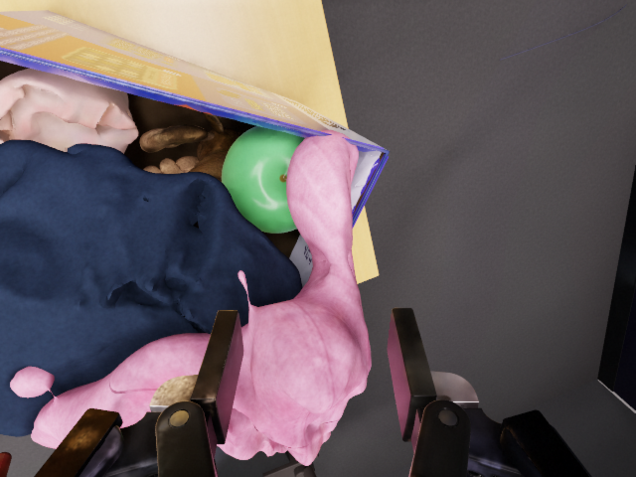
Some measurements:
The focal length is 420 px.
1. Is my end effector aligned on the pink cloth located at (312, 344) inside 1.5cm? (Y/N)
N.
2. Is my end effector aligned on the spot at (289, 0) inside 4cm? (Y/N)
N.
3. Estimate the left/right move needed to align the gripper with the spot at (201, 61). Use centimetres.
Left: 11.6cm.
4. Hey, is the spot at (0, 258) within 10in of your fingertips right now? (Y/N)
Y.
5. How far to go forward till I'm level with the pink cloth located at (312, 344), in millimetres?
19mm.
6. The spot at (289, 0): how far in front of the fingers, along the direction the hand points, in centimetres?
36.5cm.
